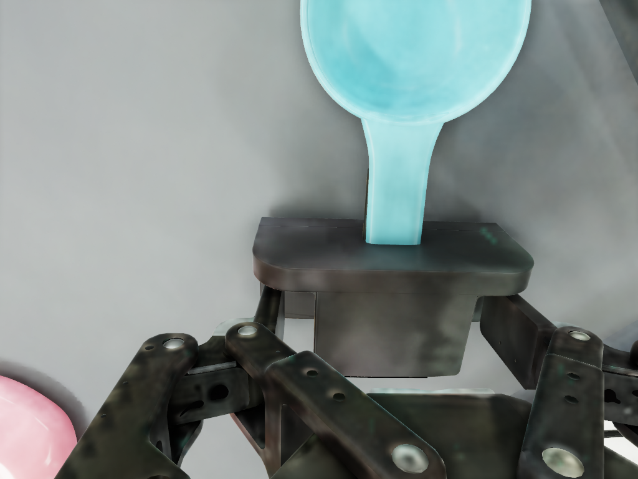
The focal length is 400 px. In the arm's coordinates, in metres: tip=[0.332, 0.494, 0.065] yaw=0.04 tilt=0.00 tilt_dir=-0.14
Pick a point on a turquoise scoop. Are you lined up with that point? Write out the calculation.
Turquoise scoop: pixel (446, 58)
Where the gripper would land: (377, 287)
Offset right in the image ≈ 0.021 m
Offset up in the image ≈ 0.091 m
Image right, in the arm's axes = (cos(yaw), sin(yaw)) = (cos(0.04), sin(0.04)) = (0.999, 0.040)
Image up, in the arm's axes = (-sin(yaw), cos(yaw)) = (-0.040, 0.999)
Move = offset right × image right + offset up × image up = 0.021 × (0.999, 0.040) + 0.091 × (-0.040, 0.999) = (0.017, 0.092) m
New position = tip + move = (0.332, 0.494) + (0.017, 0.092) = (0.349, 0.586) m
Distance to move = √(0.017² + 0.092²) = 0.094 m
Lined up (within 0.02 m)? 0.094 ≥ 0.02, so no
